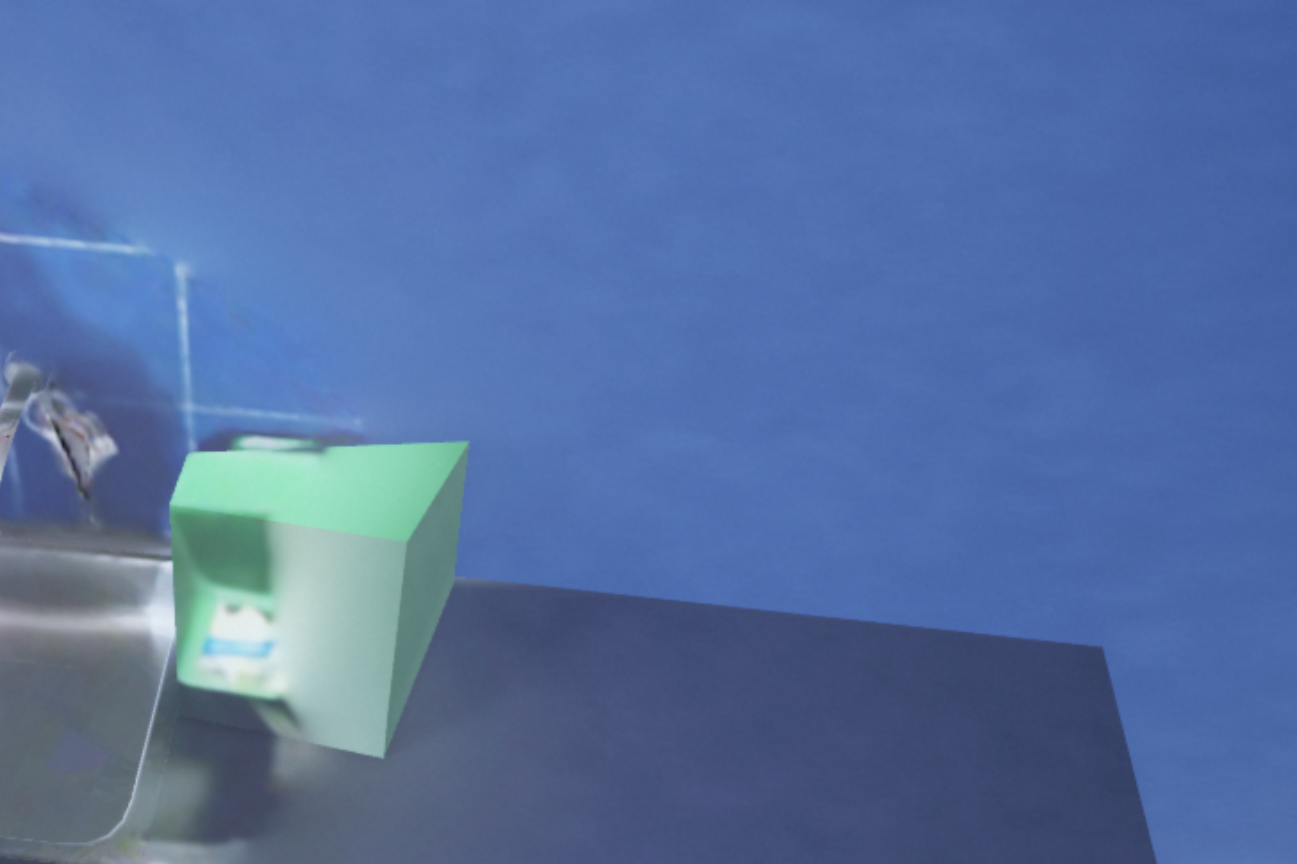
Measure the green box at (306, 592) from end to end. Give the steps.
Real span ≈ 30.0 cm
Opposite edges: (290, 738), (322, 448)
Apparent span = √((322 - 290)² + (738 - 448)²) = 292 px
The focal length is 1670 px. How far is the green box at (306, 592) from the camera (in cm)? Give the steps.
Distance = focal length · real span / apparent span = 1670 · 30.0 / 292 = 171.6 cm
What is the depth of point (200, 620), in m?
1.652
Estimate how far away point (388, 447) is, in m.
1.687
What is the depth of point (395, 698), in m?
1.673
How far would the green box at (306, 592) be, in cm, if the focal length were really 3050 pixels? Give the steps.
Distance = focal length · real span / apparent span = 3050 · 30.0 / 292 = 313.4 cm
